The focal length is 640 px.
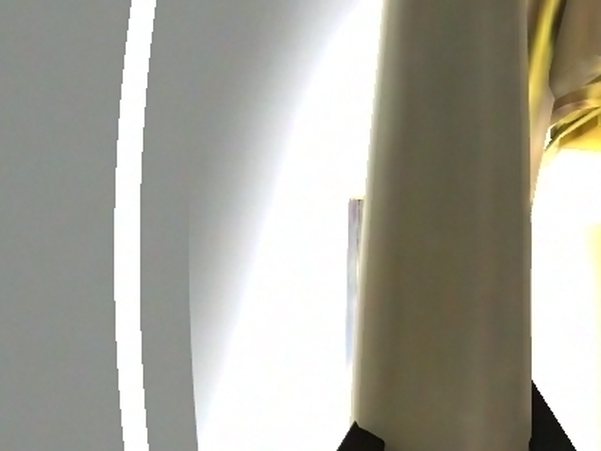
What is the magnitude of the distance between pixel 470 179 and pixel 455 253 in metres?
0.012

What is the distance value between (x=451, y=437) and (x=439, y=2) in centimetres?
7.8

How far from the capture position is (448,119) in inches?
4.05

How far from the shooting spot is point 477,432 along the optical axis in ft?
0.273

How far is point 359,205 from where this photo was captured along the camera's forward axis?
1108mm

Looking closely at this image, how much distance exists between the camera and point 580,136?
25.6cm

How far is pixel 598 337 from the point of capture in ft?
1.159

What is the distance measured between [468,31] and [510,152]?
25 mm

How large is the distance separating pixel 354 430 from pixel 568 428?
39.0cm

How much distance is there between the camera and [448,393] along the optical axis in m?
0.087

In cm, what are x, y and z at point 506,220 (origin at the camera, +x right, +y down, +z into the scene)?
(3.2, -0.1, 9.5)

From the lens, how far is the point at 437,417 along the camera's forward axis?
8.7 centimetres

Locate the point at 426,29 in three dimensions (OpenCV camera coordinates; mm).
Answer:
(22, -36, 112)

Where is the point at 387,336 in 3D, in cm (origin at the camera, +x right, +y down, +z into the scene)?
(1.3, 1.7, 9.6)

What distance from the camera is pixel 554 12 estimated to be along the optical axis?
0.278 m

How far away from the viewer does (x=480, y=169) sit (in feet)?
0.319

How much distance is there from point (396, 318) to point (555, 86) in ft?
0.866
